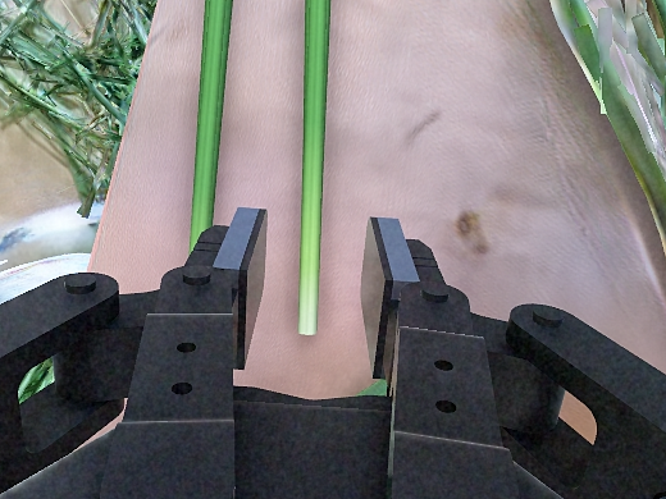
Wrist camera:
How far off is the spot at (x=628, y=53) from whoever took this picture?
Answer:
21.4 cm
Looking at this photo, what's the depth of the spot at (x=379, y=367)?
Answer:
13.1 cm
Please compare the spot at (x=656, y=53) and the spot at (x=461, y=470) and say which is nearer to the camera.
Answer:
the spot at (x=461, y=470)
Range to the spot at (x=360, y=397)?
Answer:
9.1 cm
